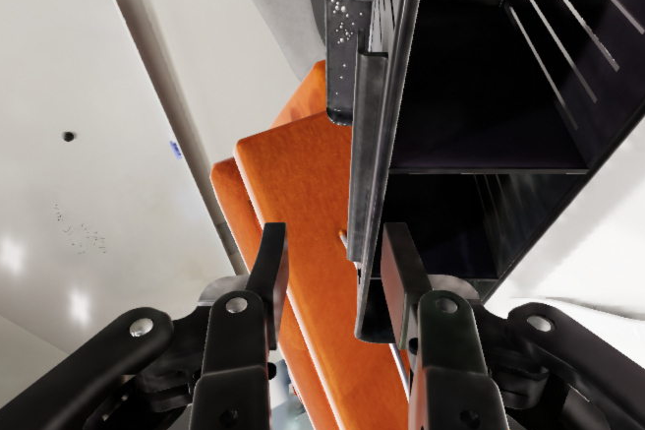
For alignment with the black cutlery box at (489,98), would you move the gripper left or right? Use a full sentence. With respect to the fingers, the black cutlery box at (489,98) is located on the right.
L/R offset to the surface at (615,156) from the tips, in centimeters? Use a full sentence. The sideways correction needed to align the end effector with the surface at (615,156) is 11.4cm to the right.
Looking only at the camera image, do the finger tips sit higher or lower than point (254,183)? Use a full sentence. In the camera image, the finger tips appear lower than point (254,183).
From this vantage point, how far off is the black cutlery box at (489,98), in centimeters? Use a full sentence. From the viewpoint of this photo, the black cutlery box at (489,98) is 12.5cm away.
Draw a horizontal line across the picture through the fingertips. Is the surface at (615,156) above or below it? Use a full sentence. In the picture, the surface at (615,156) is above the fingertips.
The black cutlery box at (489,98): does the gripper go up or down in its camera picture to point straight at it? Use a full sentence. In image space, the end effector points at the black cutlery box at (489,98) after moving up.
